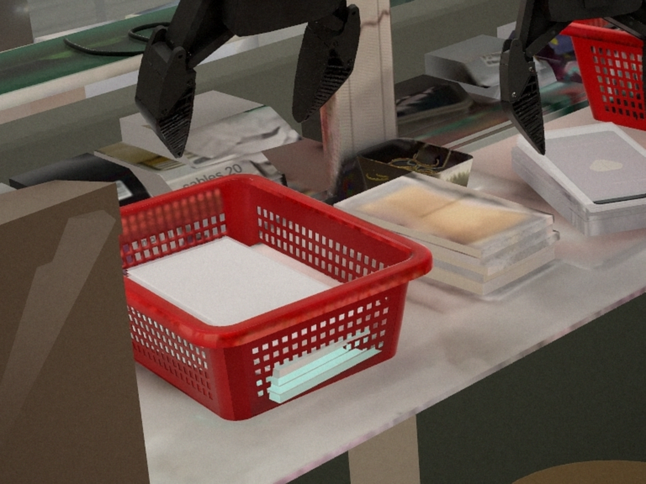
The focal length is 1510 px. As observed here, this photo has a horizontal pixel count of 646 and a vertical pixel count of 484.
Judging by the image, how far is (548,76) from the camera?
5.283ft

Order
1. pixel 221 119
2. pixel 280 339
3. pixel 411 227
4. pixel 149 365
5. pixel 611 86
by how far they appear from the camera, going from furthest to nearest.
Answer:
pixel 611 86, pixel 221 119, pixel 411 227, pixel 149 365, pixel 280 339

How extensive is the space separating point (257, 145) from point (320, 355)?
0.370 metres

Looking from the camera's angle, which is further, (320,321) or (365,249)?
(365,249)

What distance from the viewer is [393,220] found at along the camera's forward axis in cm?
116.8

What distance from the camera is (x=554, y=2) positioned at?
1.211 m

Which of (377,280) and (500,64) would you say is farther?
(500,64)

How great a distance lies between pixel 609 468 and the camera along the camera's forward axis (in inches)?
58.91

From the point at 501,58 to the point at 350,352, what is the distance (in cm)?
35.5

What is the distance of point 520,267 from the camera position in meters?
1.139

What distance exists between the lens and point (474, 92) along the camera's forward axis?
62.90 inches

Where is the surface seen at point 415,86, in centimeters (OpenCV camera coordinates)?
(9.6, -16.1, 156.4)

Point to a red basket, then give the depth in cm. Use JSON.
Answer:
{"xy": [228, 344], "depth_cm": 91.8}

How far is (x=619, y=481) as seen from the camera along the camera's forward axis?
147.2 cm

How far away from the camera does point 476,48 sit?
1.601 metres

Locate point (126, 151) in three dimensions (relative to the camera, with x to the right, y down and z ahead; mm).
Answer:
(-174, -80, 1338)

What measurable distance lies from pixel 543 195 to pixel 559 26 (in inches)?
5.81

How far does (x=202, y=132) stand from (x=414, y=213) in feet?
0.771
